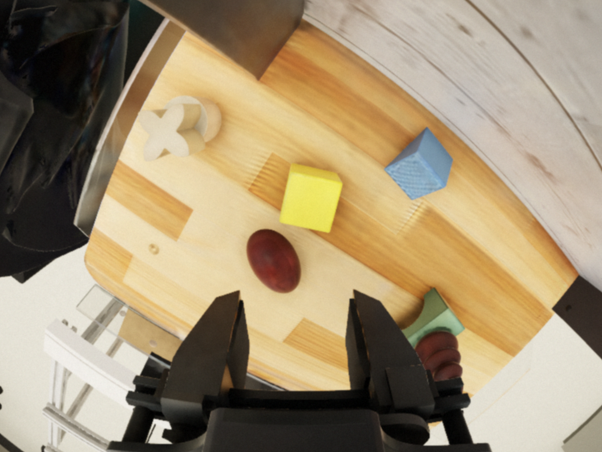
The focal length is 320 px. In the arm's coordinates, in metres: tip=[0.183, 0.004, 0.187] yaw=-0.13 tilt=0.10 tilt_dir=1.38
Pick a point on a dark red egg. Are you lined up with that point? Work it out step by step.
Dark red egg: pixel (276, 260)
Going straight down, the gripper lands at: (300, 228)
Offset right in the image: about -0.015 m
Offset up in the image: about -0.015 m
Image right, in the arm's axes = (cos(yaw), sin(yaw)) = (cos(-0.13), sin(-0.13)) = (0.992, -0.130)
Image up, in the arm's axes = (-sin(yaw), cos(yaw)) = (0.130, 0.992)
Move = offset right * image right + offset up * image up = -0.015 * (0.992, -0.130) + (-0.015) * (0.130, 0.992) = (-0.017, -0.013) m
Target = tip + move = (0.183, 0.004) + (-0.017, -0.013) = (0.166, -0.009) m
Length of the move = sqrt((-0.017)^2 + (-0.013)^2) = 0.021 m
Lined up (within 0.02 m)? 0.021 >= 0.02, so no
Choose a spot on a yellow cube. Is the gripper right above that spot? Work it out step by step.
Yellow cube: pixel (305, 189)
Going straight down, the gripper lands at: (300, 228)
Offset right in the image: about 0.003 m
Offset up in the image: about 0.034 m
Image right, in the arm's axes = (cos(yaw), sin(yaw)) = (cos(-0.13), sin(-0.13)) = (0.992, -0.130)
Image up, in the arm's axes = (-sin(yaw), cos(yaw)) = (0.130, 0.992)
Move = offset right * image right + offset up * image up = 0.003 * (0.992, -0.130) + 0.034 * (0.130, 0.992) = (0.007, 0.033) m
Target = tip + move = (0.183, 0.004) + (0.007, 0.033) = (0.190, 0.037) m
Length of the move = sqrt(0.007^2 + 0.033^2) = 0.034 m
Lined up (within 0.02 m)? 0.034 >= 0.02, so no
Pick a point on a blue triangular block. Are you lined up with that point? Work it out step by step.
Blue triangular block: pixel (416, 160)
Going straight down, the gripper lands at: (300, 228)
Offset right in the image: about 0.067 m
Offset up in the image: about 0.048 m
Image right, in the arm's axes = (cos(yaw), sin(yaw)) = (cos(-0.13), sin(-0.13)) = (0.992, -0.130)
Image up, in the arm's axes = (-sin(yaw), cos(yaw)) = (0.130, 0.992)
Move = offset right * image right + offset up * image up = 0.067 * (0.992, -0.130) + 0.048 * (0.130, 0.992) = (0.073, 0.039) m
Target = tip + move = (0.183, 0.004) + (0.073, 0.039) = (0.256, 0.043) m
Length of the move = sqrt(0.073^2 + 0.039^2) = 0.083 m
Lined up (within 0.02 m)? 0.083 >= 0.02, so no
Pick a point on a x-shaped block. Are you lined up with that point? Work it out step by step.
X-shaped block: pixel (163, 141)
Going straight down, the gripper lands at: (300, 228)
Offset right in the image: about -0.062 m
Offset up in the image: about 0.064 m
Image right, in the arm's axes = (cos(yaw), sin(yaw)) = (cos(-0.13), sin(-0.13)) = (0.992, -0.130)
Image up, in the arm's axes = (-sin(yaw), cos(yaw)) = (0.130, 0.992)
Move = offset right * image right + offset up * image up = -0.062 * (0.992, -0.130) + 0.064 * (0.130, 0.992) = (-0.053, 0.072) m
Target = tip + move = (0.183, 0.004) + (-0.053, 0.072) = (0.130, 0.076) m
Length of the move = sqrt((-0.053)^2 + 0.072^2) = 0.089 m
Lined up (within 0.02 m)? 0.089 >= 0.02, so no
